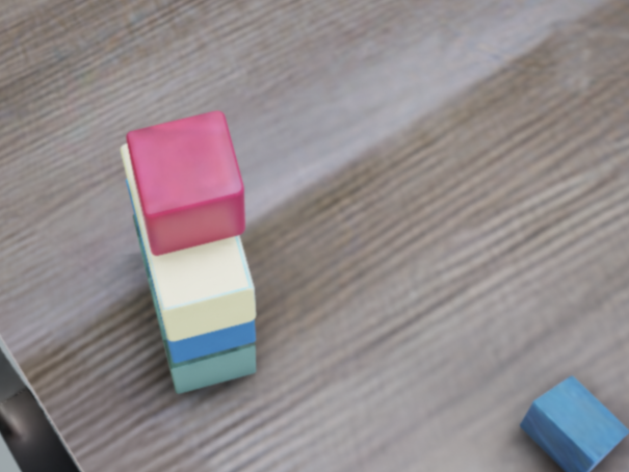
Question: What's the distance from my viewpoint to point (134, 127)? Tell me briefly.
Answer: Point (134, 127) sits 21.1 inches from the camera.

Question: distance camera the yellow rectangular block at pixel (190, 303)
Answer in a sentence.
Answer: The distance between the camera and the yellow rectangular block at pixel (190, 303) comes out to 16.2 inches.

Question: Is point (225, 428) or the red cube block at pixel (172, 183) the nearer one? Answer in a sentence.
Answer: The nearer to the camera, of point (225, 428) and the red cube block at pixel (172, 183), is the red cube block at pixel (172, 183).

Question: Need depth of point (345, 445) from the camera. Tell me briefly.
Answer: The depth at point (345, 445) is 19.1 inches.

Question: camera to point (83, 60) distance pls
Tell me briefly.
Answer: The camera is separated from point (83, 60) by 21.6 inches.

